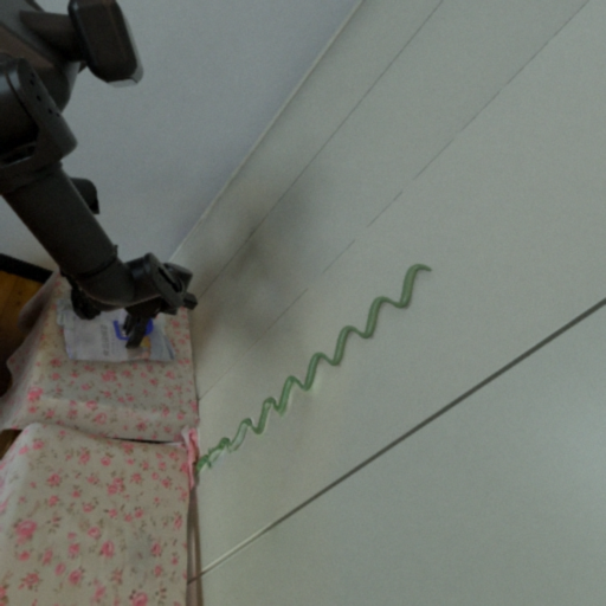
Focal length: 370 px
Input: Which is closest to the camera between point (553, 284) and the cabinet door at (382, 33)?
Output: Point (553, 284)
Input: Depth to point (388, 38), please.
Output: 106.4 cm
Input: How far is point (245, 513) from me, looking through this camera?
Output: 82.7 cm
Input: Can you measure point (252, 243) to the cabinet door at (382, 33)?
Output: 74.2 cm
Input: Point (233, 284) from point (553, 284), distance?
Output: 93.0 cm
Input: If I drew a straight line from point (245, 513) to point (388, 38), how long would it be?
Output: 131.9 cm
Input: How far does the camera sit from point (252, 243)?
Output: 124.4 cm
Input: Tell which is farther away: point (52, 249) or point (233, 284).
Output: Point (233, 284)
